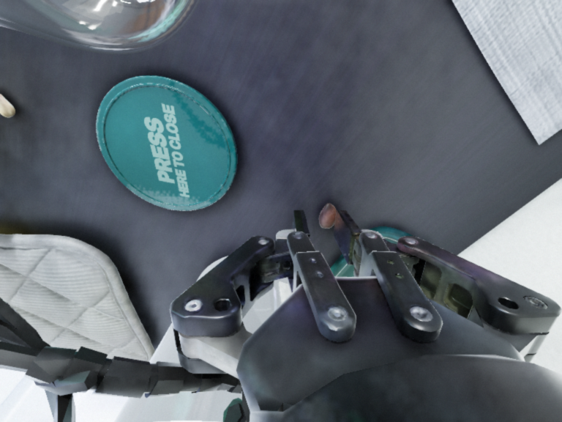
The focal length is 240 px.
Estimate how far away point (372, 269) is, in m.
0.103
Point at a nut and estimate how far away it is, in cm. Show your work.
Position in the image: (324, 214)
Opposite edges: (325, 228), (329, 202)
Size in pixels = √((329 − 325)² + (228 − 202)²) = 26 px
Physical size ≈ 2.0 cm
Depth = focal length × physical size / size in pixels = 240 × 2.0 / 26 = 18.5 cm
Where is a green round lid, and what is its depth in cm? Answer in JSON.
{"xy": [185, 160], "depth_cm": 15.5}
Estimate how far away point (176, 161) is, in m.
0.156
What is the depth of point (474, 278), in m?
0.095
